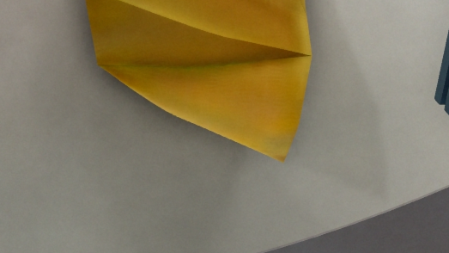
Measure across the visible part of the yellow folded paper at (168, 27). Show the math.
Real size ~ 5.1 cm
Edge pixels: (90, 27), (307, 27)
Apparent size = 307 - 90 = 217 px
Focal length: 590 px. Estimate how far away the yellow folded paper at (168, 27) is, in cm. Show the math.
Depth = focal length * real size / apparent size = 590 * 5.1 / 217 = 13.9 cm
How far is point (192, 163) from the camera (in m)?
0.17
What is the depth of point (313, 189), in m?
0.17
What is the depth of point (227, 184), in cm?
16.7
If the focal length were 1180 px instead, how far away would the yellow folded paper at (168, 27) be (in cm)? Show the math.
Depth = focal length * real size / apparent size = 1180 * 5.1 / 217 = 27.7 cm
